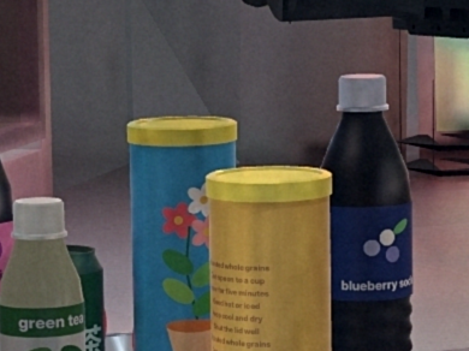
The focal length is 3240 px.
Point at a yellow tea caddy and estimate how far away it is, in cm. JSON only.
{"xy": [280, 275], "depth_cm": 173.7}
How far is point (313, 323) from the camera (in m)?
1.75
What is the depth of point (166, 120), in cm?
203.3
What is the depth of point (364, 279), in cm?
205.2
